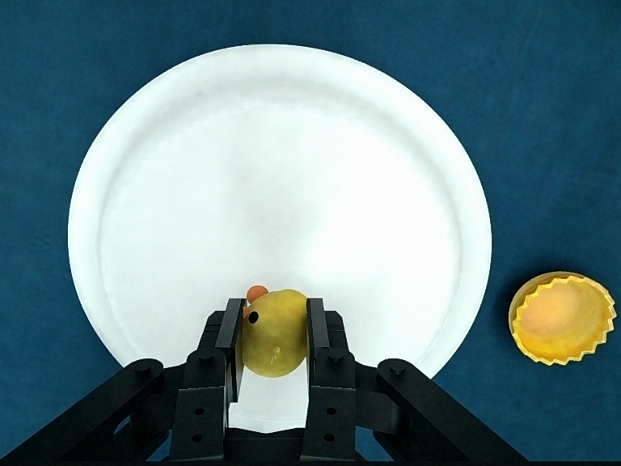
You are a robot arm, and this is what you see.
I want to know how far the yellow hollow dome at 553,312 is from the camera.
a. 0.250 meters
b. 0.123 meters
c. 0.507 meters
a

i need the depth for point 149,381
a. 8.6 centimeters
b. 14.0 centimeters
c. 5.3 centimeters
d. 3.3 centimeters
b

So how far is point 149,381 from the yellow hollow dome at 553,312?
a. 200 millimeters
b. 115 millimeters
a

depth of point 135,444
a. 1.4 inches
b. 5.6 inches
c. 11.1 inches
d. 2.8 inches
b

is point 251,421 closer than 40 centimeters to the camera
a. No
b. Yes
b

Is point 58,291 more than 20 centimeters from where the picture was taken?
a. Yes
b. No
a

